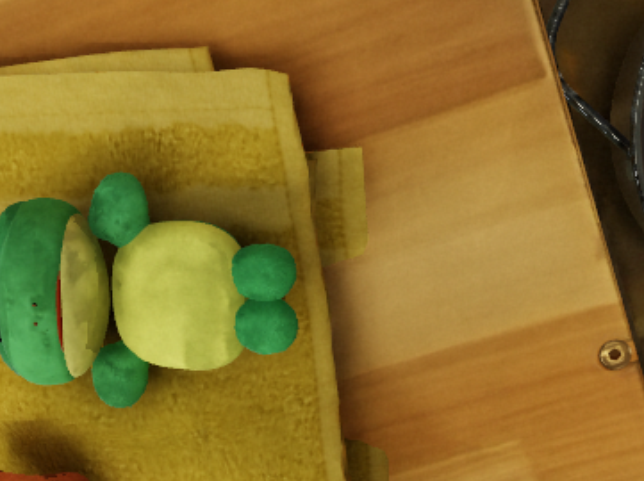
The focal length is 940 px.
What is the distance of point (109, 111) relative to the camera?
0.774ft

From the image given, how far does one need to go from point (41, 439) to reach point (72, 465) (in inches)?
0.42

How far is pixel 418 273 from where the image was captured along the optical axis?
0.808ft

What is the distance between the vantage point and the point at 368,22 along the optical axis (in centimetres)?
23.1

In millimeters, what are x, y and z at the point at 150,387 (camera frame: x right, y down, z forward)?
(-43, 37, 235)

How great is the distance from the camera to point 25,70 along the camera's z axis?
9.38 inches

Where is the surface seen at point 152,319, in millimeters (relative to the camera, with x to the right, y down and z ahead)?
(-39, 18, 218)

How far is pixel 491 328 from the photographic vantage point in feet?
0.814

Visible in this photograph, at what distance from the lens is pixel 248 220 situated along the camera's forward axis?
0.762ft

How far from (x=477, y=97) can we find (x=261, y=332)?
0.080 m

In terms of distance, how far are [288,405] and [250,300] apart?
39mm

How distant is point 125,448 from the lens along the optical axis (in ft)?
0.778

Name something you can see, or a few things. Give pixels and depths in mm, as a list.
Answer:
- green toy (191, 319): 216 mm

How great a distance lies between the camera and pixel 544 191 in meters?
0.237

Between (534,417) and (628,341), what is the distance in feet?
0.109
